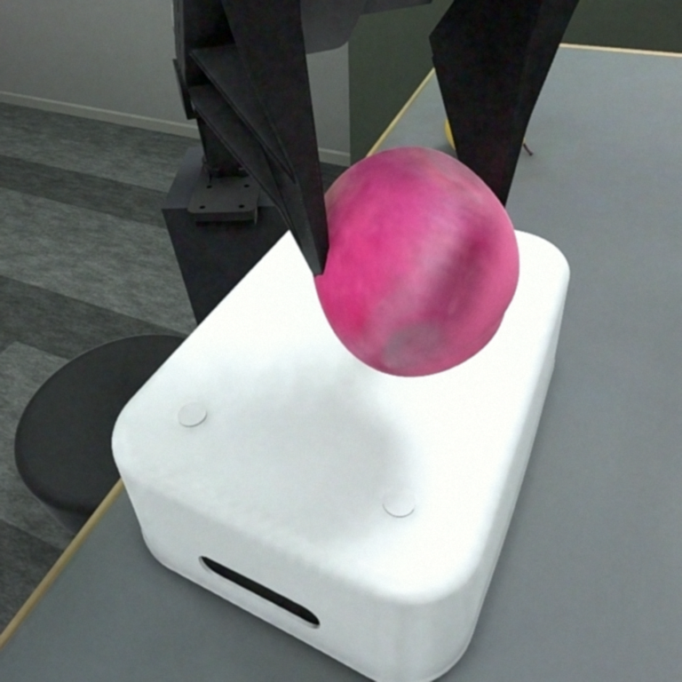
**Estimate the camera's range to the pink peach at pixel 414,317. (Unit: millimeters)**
160 mm.

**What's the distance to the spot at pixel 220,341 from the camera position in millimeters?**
299 mm.

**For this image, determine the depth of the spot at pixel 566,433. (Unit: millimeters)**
359 mm.

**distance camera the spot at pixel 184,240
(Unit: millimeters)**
602 mm.

